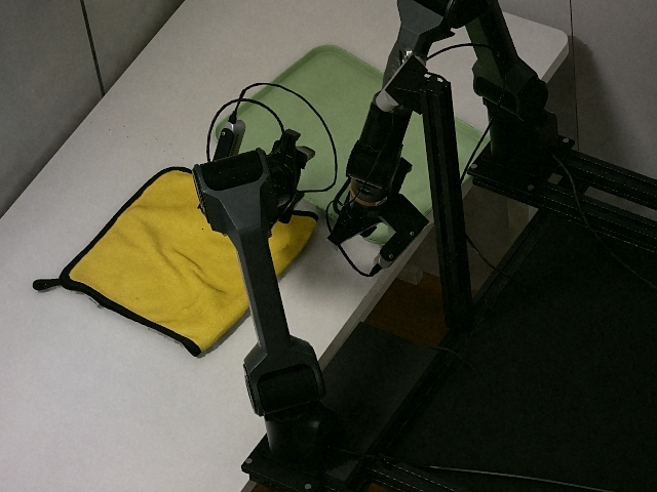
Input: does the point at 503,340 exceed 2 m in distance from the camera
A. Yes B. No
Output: A
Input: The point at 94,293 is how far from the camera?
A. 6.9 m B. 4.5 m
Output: B
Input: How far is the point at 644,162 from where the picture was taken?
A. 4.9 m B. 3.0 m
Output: A
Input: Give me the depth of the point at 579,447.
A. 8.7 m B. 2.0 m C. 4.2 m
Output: C
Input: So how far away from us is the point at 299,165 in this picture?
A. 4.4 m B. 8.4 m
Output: A
